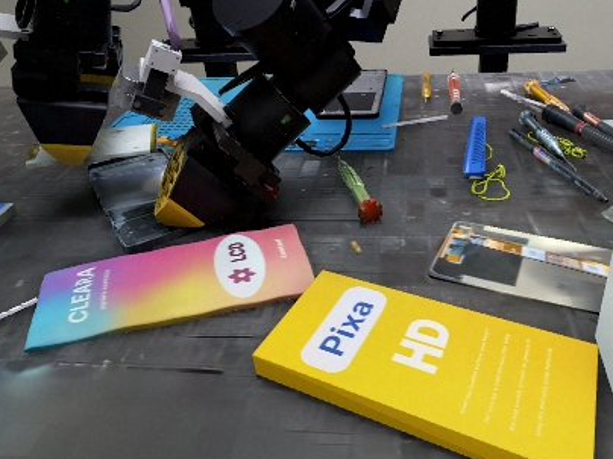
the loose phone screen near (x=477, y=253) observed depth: 0.40 m
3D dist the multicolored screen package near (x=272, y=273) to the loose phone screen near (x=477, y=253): 0.15 m
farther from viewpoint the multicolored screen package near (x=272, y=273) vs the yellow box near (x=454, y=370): the multicolored screen package
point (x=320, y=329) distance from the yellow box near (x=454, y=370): 0.08 m
